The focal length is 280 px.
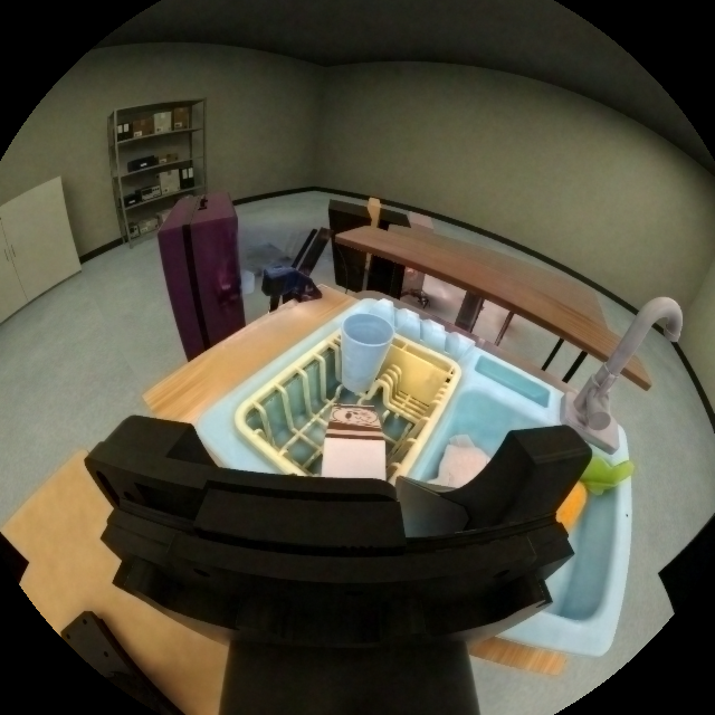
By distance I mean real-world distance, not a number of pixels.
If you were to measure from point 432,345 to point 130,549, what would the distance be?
0.958 ft

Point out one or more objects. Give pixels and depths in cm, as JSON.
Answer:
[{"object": "yellow dish rack", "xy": [425, 384], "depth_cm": 27.7}, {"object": "gray toy faucet spout", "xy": [641, 327], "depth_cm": 15.5}, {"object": "gray toy faucet knob", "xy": [596, 411], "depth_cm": 18.3}, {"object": "blue clamp", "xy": [275, 285], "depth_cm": 42.2}, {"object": "blue cup", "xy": [372, 346], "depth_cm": 23.0}]

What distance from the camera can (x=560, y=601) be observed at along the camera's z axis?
0.136 meters

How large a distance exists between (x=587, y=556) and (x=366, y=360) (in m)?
0.292

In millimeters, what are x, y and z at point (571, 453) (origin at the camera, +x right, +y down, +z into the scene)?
(43, 19, 43)

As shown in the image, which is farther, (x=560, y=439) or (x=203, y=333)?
(x=203, y=333)

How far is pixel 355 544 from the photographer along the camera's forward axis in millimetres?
30

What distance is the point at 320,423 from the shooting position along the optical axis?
0.898 feet

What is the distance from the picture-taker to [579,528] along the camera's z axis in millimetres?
189

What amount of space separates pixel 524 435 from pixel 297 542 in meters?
0.047

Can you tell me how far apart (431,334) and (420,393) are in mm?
63

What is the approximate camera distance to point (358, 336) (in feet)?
0.909

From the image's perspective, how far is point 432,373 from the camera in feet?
0.883

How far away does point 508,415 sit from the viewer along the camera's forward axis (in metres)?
0.253

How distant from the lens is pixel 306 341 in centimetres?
28.5

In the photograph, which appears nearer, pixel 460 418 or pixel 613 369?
pixel 613 369

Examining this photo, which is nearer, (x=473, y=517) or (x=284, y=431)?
(x=473, y=517)

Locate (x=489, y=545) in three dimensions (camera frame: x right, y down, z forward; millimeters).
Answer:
(17, 24, 28)
